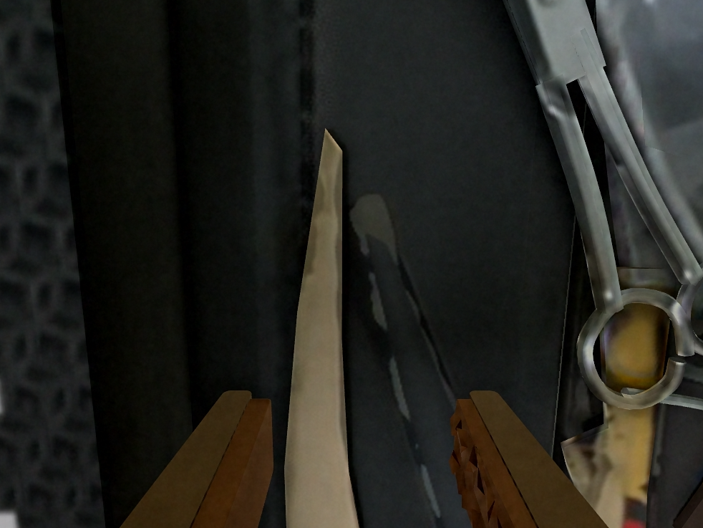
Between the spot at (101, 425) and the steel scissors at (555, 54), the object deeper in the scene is the steel scissors at (555, 54).
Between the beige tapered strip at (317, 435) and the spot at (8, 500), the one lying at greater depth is the beige tapered strip at (317, 435).
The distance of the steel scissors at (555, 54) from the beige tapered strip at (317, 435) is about 0.090 m.
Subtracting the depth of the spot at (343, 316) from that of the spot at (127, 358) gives -0.026 m.
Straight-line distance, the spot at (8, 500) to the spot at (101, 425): 0.018 m.
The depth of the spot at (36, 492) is 0.069 m.
